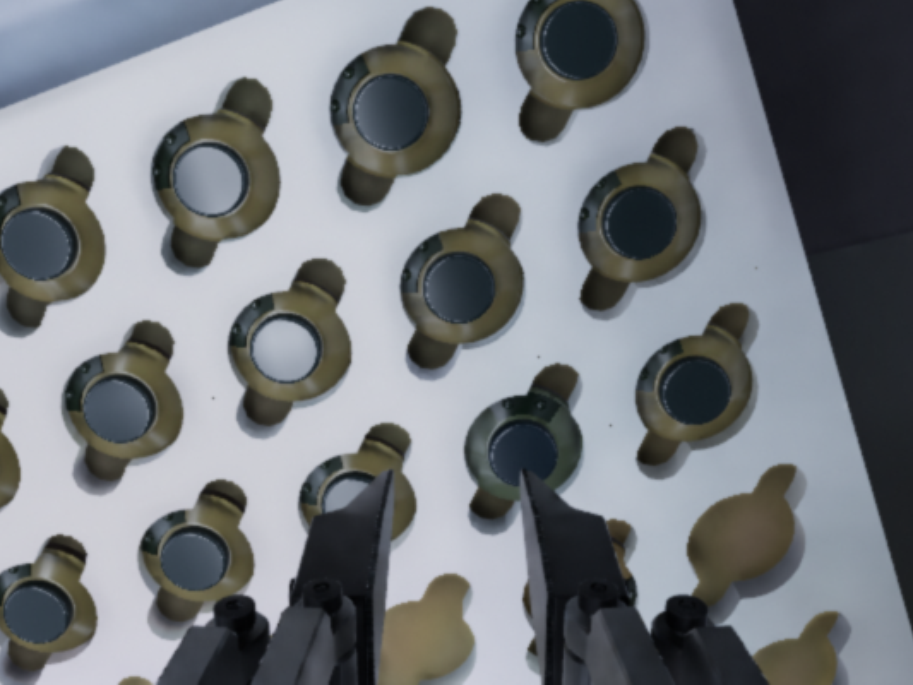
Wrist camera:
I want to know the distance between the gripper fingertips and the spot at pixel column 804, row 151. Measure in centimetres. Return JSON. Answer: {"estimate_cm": 44.2}
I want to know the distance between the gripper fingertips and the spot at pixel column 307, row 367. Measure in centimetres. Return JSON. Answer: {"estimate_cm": 5.1}
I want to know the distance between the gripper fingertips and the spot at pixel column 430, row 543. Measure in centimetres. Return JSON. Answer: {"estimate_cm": 5.0}
